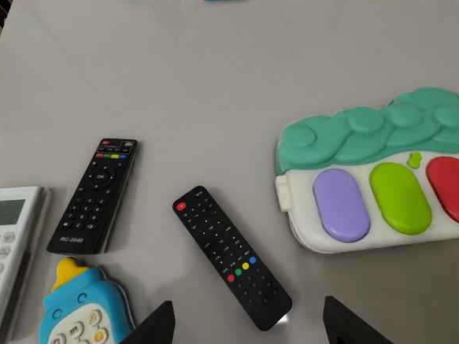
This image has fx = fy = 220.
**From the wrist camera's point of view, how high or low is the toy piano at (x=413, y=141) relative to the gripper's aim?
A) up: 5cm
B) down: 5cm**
A

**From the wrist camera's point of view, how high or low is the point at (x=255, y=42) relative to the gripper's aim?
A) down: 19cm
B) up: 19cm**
B

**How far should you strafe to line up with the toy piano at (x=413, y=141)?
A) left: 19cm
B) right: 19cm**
B

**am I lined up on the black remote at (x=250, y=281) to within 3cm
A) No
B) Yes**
A

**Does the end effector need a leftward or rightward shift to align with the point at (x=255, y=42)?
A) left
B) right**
B

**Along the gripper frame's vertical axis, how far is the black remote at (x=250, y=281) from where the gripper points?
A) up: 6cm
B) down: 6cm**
B

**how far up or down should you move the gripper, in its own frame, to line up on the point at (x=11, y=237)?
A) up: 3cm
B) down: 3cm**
B

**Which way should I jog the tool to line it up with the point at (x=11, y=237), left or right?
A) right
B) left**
B

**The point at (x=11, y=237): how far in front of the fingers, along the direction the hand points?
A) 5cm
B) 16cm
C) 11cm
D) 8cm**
C

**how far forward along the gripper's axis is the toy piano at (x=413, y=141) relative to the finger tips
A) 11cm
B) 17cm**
B

